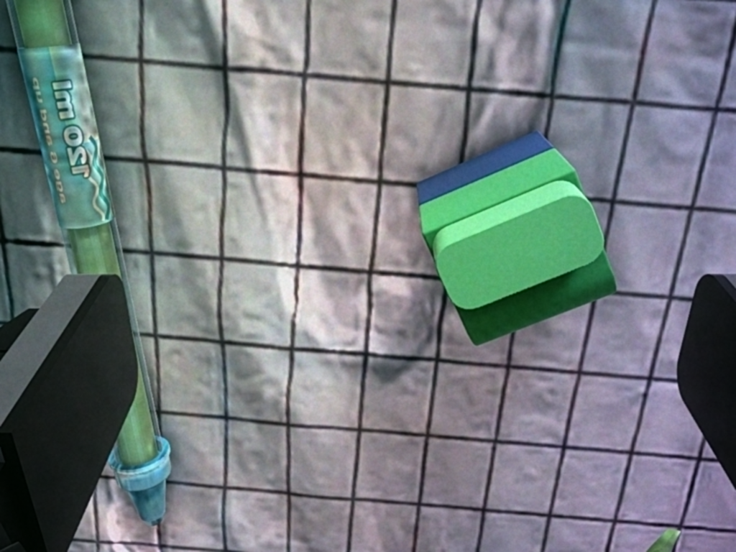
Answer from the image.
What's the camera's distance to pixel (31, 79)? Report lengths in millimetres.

Around 319 millimetres.

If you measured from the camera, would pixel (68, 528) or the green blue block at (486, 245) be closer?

That's pixel (68, 528).

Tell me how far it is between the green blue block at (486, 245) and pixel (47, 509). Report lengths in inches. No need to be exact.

Looks like 8 inches.

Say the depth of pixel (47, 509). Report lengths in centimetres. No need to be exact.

Around 8 centimetres.

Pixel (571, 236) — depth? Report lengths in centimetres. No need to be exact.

27 centimetres, roughly.

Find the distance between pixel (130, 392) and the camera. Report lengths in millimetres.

The depth is 113 millimetres.

